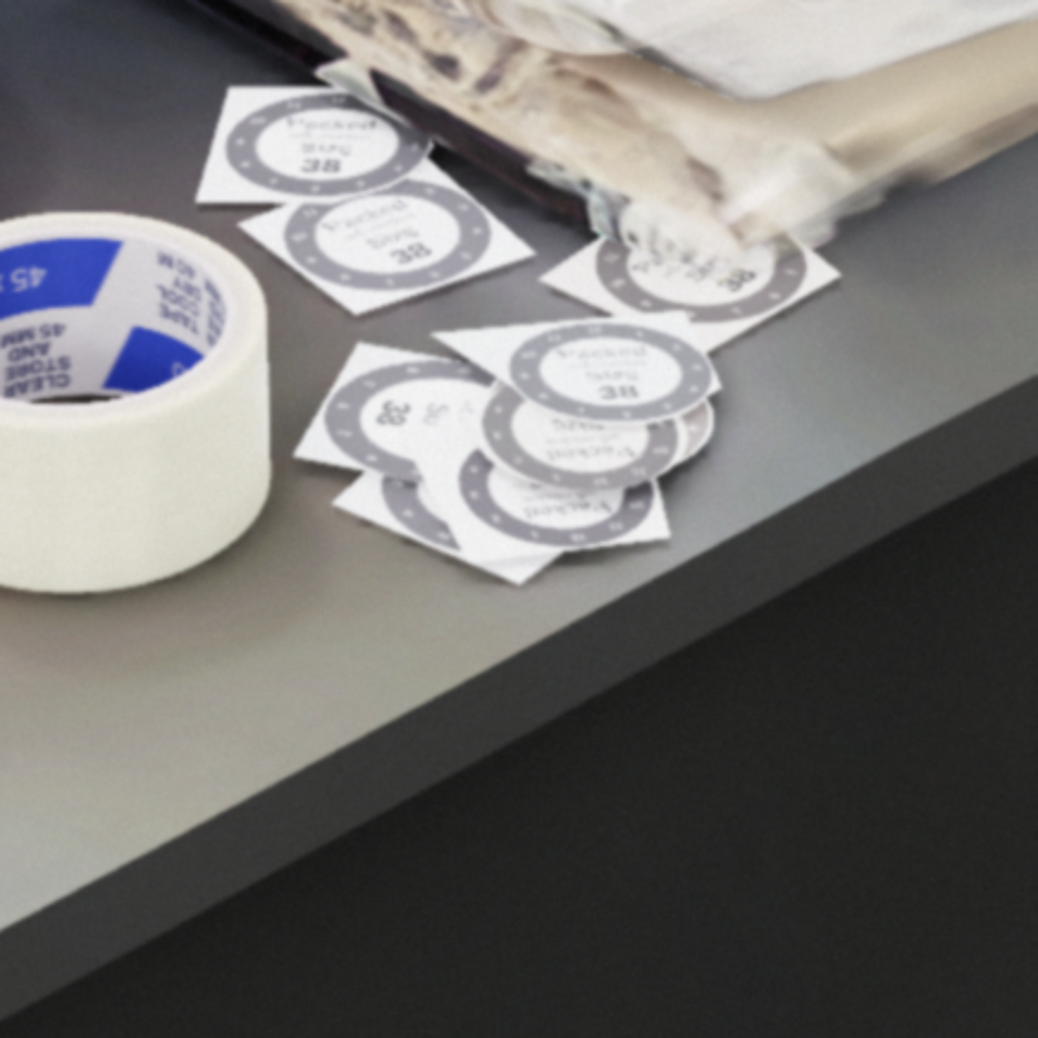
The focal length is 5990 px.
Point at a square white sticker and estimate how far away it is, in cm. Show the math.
Location: (318, 122)
Endpoints: (212, 145), (434, 145)
Apparent span = 434 - 212 = 222 px
True span: about 5.7 cm
Depth = focal length * true span / apparent span = 5990 * 5.7 / 222 = 153.8 cm
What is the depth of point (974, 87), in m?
1.52
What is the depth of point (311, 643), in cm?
137.9
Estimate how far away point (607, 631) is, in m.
1.39
